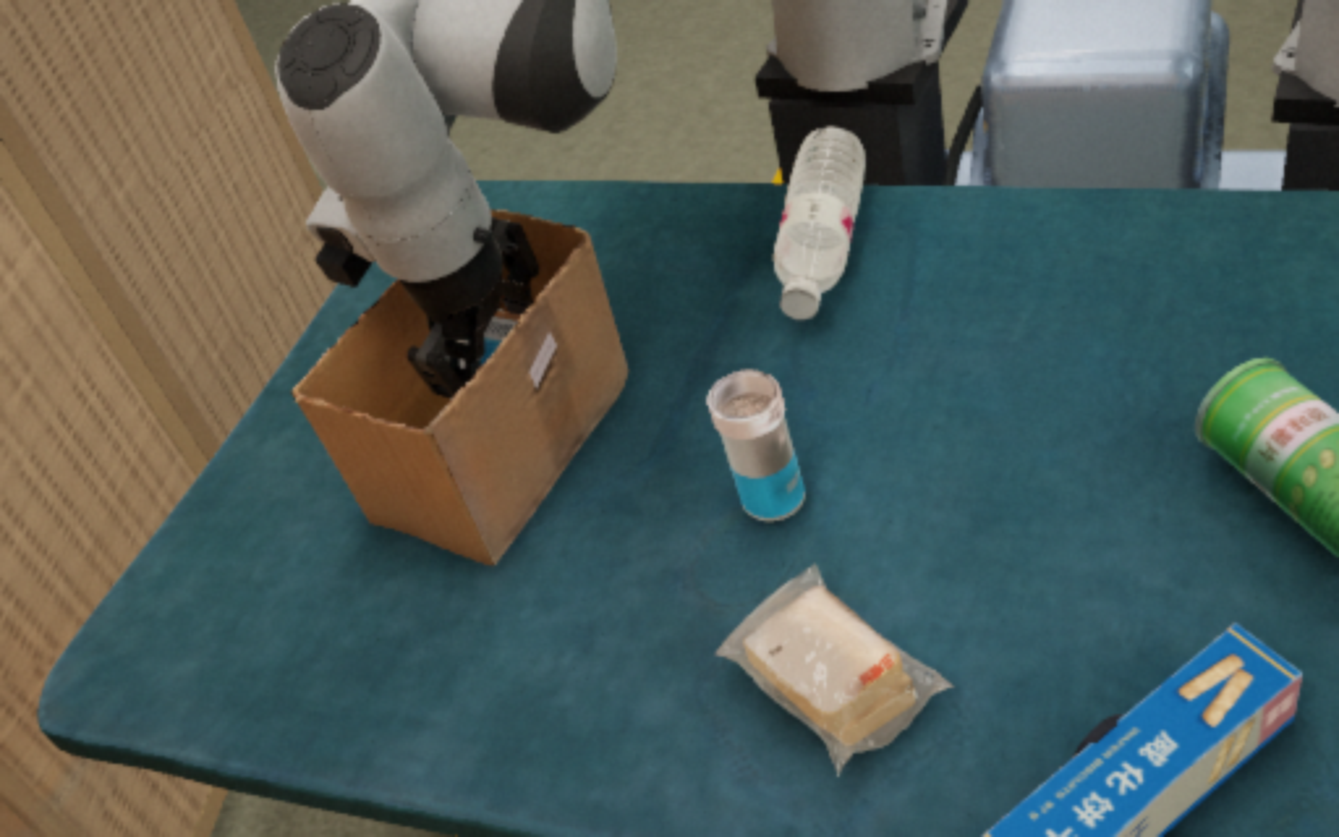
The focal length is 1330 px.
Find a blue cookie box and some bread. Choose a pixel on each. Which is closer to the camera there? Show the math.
Blue cookie box: at (1133, 754), depth ≈ 73.0 cm
Bread: at (788, 660), depth ≈ 81.3 cm
Compare the depths: 73.0 < 81.3
Closer to the camera: blue cookie box
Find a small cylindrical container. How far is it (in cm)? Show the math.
Pixel: (764, 469)
Edges: (735, 480), (797, 462)
Apparent size = √((797 − 735)² + (480 − 462)²) = 65 px
True size ≈ 4.6 cm
Distance = focal length × true size ÷ apparent size = 1330 × 4.6 ÷ 65 = 94.1 cm
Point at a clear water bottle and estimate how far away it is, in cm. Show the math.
Pixel: (806, 226)
Edges: (784, 200), (854, 215)
Apparent size = √((854 − 784)² + (215 − 200)²) = 72 px
True size ≈ 6.2 cm
Distance = focal length × true size ÷ apparent size = 1330 × 6.2 ÷ 72 = 114.5 cm
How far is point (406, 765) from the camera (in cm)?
88.5
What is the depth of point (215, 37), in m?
1.84
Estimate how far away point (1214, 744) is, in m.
0.72
